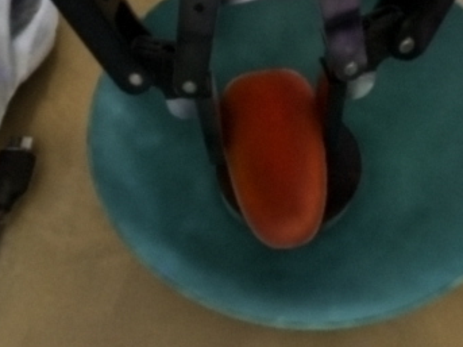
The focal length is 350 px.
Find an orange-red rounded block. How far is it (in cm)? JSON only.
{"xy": [293, 200], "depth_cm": 14.2}
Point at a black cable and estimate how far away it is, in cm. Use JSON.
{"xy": [3, 184], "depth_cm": 20.0}
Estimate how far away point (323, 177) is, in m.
0.15
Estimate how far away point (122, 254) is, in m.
0.19
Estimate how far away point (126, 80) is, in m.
0.13
